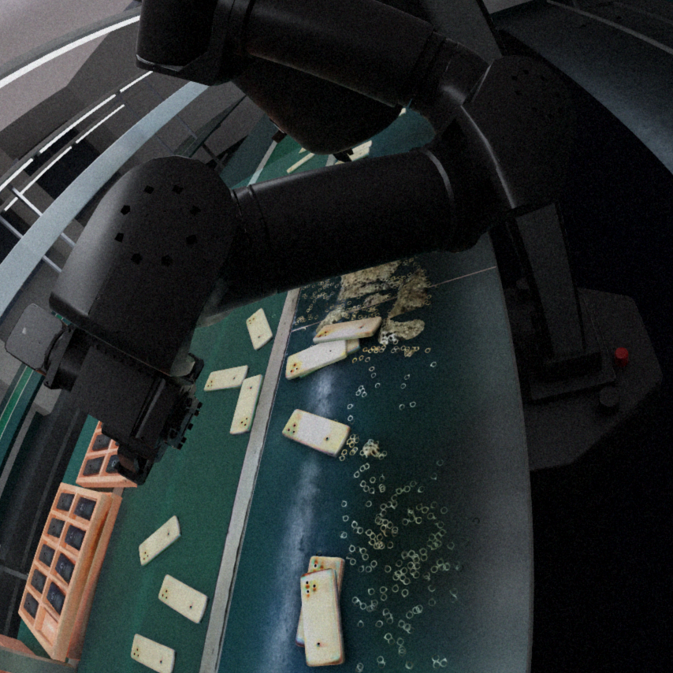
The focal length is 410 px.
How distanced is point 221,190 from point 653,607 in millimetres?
1213

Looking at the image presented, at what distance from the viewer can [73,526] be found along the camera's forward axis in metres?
0.746

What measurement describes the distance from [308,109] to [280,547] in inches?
22.65

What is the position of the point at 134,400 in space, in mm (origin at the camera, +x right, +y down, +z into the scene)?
(-116, 36, 216)

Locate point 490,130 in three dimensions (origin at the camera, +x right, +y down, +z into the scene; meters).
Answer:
(0.093, -0.125, 0.218)

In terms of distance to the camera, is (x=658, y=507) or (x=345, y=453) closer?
(x=345, y=453)

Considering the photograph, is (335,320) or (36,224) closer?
(36,224)

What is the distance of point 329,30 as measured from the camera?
257 mm

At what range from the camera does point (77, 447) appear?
3.659 ft

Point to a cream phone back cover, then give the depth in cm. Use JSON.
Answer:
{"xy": [184, 593], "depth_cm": 54.2}

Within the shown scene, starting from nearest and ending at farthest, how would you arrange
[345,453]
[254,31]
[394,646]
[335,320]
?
[254,31]
[394,646]
[345,453]
[335,320]

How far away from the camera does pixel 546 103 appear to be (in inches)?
9.00

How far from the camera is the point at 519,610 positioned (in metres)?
0.319

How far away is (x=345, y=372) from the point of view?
664mm

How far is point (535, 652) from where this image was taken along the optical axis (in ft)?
2.480

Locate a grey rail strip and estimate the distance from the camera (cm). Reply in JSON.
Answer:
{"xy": [241, 499], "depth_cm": 61.5}

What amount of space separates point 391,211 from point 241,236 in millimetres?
90

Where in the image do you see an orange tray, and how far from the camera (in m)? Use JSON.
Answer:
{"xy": [77, 632], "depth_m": 0.583}

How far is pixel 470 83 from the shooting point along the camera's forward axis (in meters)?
0.267

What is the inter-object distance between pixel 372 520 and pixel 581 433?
609 millimetres
